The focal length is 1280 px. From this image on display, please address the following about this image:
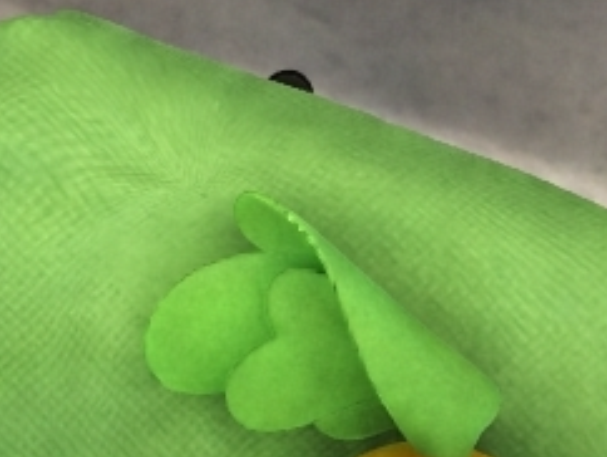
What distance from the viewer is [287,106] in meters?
0.236

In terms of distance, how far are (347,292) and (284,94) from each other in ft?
0.178

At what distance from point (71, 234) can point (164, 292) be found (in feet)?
0.063

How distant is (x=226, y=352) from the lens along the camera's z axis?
221 millimetres

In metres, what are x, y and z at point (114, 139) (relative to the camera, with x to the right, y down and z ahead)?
(-0.033, -0.015, 0.223)

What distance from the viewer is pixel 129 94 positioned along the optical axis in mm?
225

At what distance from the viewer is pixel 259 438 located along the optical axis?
22.5cm

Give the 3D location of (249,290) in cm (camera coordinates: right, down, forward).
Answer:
(-0.9, 1.1, 22.0)

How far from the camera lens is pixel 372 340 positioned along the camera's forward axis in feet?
0.660

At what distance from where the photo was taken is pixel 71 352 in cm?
22.7

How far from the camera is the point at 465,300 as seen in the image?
0.223 m

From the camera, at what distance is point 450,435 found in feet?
0.665

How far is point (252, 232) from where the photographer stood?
8.48 inches

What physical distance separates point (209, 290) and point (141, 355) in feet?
0.060

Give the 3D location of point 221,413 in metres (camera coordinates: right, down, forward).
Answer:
(-0.014, 0.033, 0.225)
